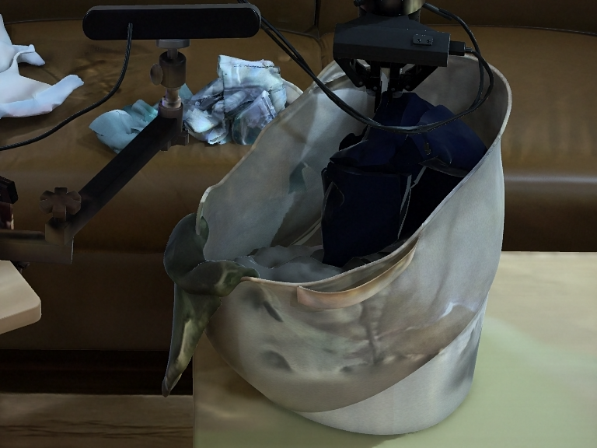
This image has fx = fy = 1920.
depth from camera for the grey fabric laundry basket @ column 317, row 358
Answer in m. Leave out the unit.
=> 2.34
what is distance of the dark olive cloth @ column 194, row 272 to the camera
Answer in m. Leave out the unit.
=> 2.25
Checking: how far is the surface at column 559, row 399 from my camera right now? Answer in m. Leave out the unit.
=> 2.56
What distance separates the surface at column 236, row 292 from the camera? Answer in m. Leave out the unit.
=> 2.25
